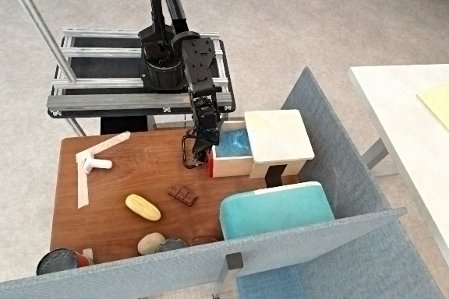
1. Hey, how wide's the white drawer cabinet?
15.0 cm.
